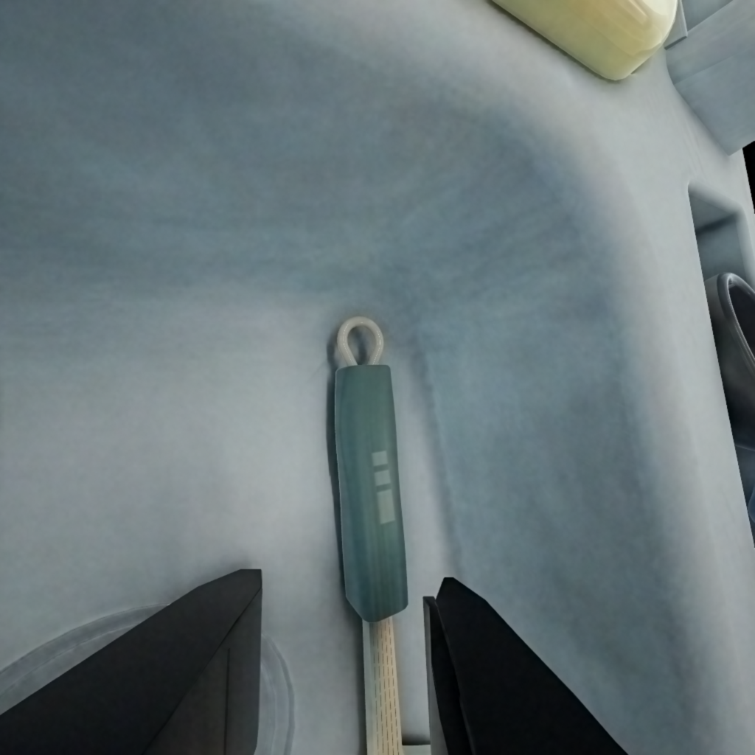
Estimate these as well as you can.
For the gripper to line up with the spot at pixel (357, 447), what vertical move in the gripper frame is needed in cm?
up by 3.4 centimeters

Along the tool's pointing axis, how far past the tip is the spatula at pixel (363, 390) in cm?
1.5 centimeters

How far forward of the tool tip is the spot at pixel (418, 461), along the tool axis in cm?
3.9 centimeters

